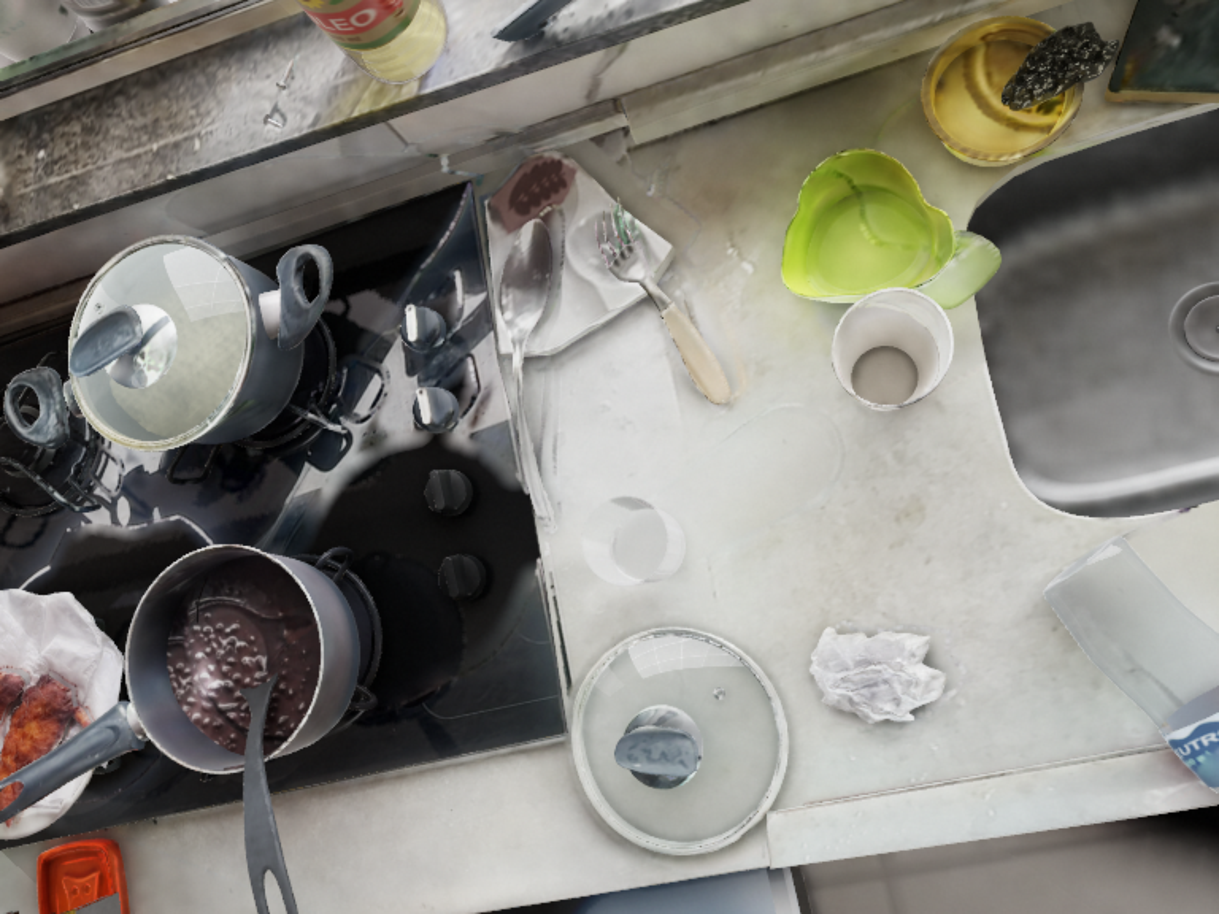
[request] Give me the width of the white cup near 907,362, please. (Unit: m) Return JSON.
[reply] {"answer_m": 0.082}
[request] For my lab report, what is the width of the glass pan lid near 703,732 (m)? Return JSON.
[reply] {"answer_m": 0.170}
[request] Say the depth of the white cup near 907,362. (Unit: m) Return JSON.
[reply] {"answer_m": 0.762}
